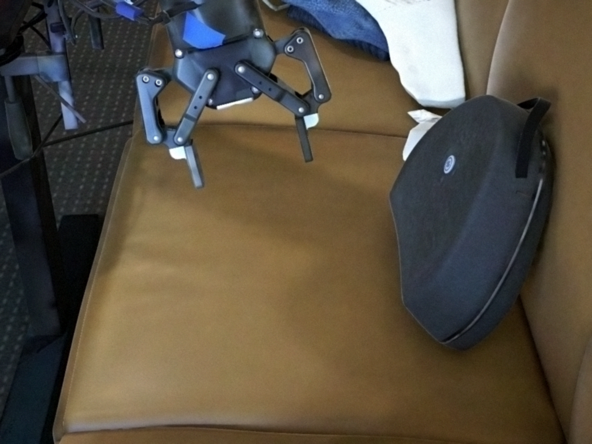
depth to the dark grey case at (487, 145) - 1039 mm
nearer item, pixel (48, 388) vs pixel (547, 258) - pixel (547, 258)
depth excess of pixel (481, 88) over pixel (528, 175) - 469 mm
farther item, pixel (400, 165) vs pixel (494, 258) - pixel (400, 165)
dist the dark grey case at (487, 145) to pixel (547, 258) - 139 mm
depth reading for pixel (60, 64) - 1273 mm
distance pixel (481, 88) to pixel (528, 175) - 495 mm
